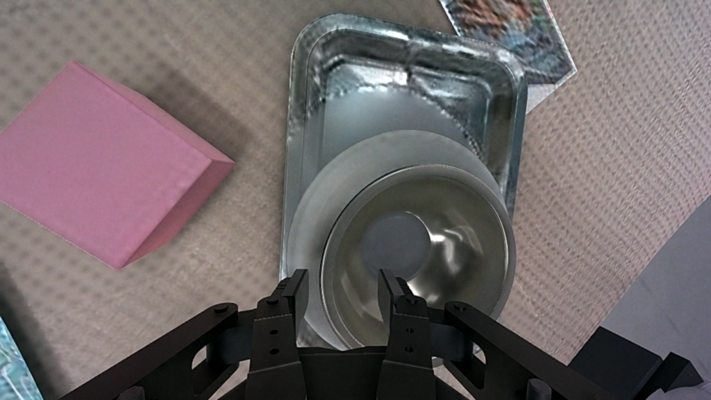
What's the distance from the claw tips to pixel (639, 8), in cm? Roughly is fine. 39
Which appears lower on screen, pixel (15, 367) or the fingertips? pixel (15, 367)
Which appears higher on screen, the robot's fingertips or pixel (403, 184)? pixel (403, 184)
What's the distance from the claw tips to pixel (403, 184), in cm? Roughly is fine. 9
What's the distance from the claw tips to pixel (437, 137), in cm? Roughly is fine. 13
